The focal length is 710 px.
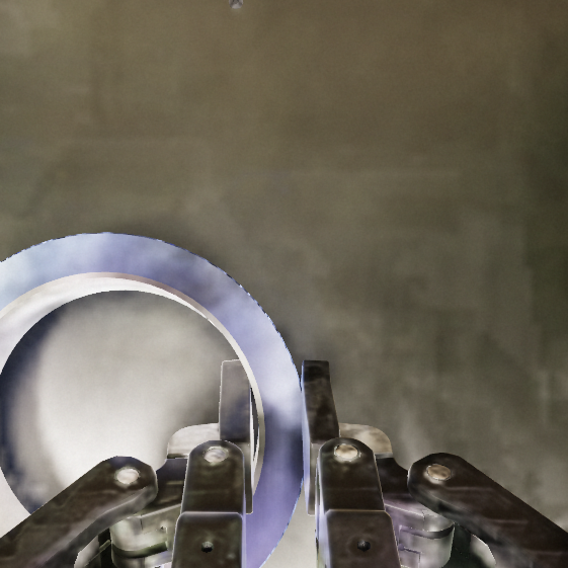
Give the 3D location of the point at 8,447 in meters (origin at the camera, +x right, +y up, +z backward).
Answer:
(-0.084, -0.049, -0.212)

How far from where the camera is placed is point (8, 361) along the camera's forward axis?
21.7cm

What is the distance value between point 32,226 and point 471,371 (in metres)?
0.146

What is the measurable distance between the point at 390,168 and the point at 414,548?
128 mm

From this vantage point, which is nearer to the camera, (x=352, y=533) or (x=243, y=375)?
(x=352, y=533)

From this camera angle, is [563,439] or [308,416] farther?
[563,439]

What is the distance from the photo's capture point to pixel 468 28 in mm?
246

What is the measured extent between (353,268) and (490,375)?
5.4 cm

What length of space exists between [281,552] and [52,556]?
0.101 m

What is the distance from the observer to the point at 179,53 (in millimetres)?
239

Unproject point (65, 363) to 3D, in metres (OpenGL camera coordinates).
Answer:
(-0.068, -0.025, -0.218)

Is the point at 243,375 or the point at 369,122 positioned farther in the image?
the point at 369,122

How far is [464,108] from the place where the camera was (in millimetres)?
240

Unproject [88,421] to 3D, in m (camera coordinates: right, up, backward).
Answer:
(-0.060, -0.042, -0.215)

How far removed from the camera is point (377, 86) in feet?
0.787

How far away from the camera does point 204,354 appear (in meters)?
0.220

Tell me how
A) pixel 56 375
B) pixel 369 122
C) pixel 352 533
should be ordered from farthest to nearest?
1. pixel 369 122
2. pixel 56 375
3. pixel 352 533

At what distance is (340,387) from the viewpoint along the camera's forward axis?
0.722ft

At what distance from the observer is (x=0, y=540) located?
4.92 inches

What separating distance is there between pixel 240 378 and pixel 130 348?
5.4 cm

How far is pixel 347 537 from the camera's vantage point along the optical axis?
12.2cm

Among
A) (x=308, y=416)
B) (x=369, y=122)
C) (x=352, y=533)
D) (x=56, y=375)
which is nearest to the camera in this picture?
(x=352, y=533)

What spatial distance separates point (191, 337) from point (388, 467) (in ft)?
0.288
